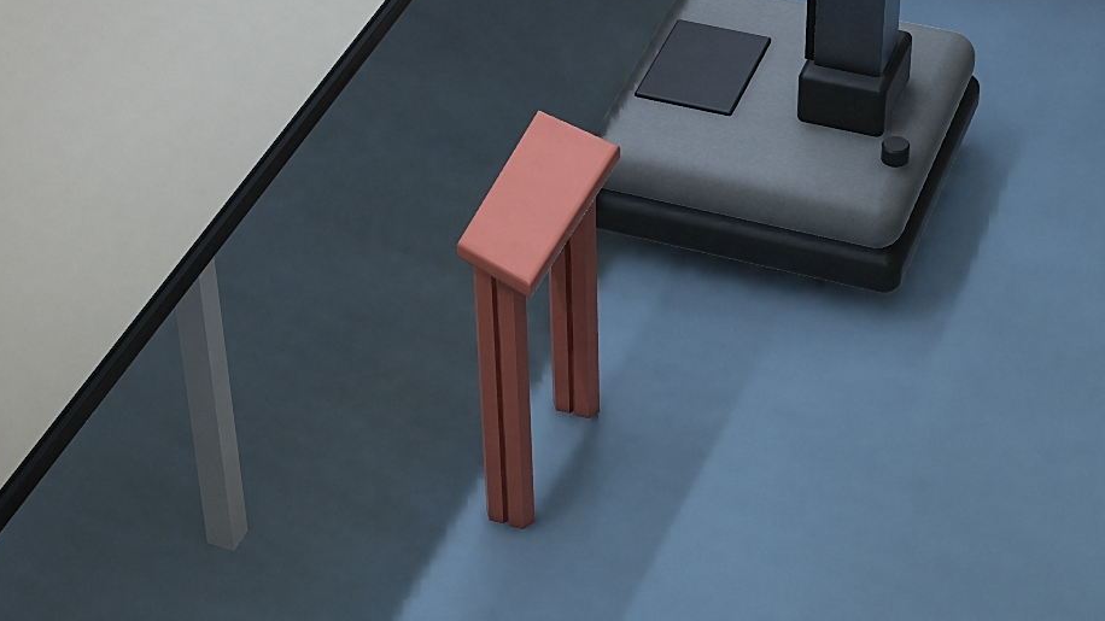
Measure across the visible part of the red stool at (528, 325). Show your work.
True size ≈ 55.2 cm
Edges: (512, 526), (545, 113)
Size in the image = √((545 − 512)² + (526 − 113)²) = 414 px
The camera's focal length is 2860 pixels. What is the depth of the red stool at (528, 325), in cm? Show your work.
Distance = focal length × true size ÷ size in the image = 2860 × 55.2 ÷ 414 = 381.3 cm
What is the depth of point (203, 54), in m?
3.403
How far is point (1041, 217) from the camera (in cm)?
426.7
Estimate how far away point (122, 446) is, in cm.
395.0
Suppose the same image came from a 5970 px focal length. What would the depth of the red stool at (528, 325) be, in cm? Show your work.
Distance = focal length × true size ÷ size in the image = 5970 × 55.2 ÷ 414 = 796.0 cm
